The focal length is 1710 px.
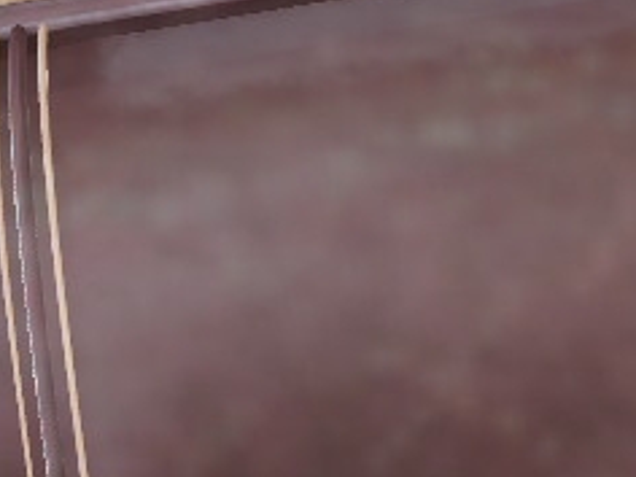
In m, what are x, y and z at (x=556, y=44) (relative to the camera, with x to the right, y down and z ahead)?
(0.028, -0.023, 0.202)

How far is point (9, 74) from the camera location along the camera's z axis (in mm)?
204

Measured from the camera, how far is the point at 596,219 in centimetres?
19.6

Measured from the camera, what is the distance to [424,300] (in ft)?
0.636

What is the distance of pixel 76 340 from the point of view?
192mm

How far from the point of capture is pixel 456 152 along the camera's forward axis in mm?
197

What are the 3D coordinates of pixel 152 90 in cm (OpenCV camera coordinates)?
(-1.9, -1.7, 20.1)

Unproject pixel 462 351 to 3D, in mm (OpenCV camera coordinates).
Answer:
(16, 13, 193)

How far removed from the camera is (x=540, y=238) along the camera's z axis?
19.5 cm

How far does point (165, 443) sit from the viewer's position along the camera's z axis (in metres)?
0.191

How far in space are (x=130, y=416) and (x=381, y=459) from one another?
1.13 inches

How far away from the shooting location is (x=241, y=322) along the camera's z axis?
0.193m

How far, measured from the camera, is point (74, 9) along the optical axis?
0.210m
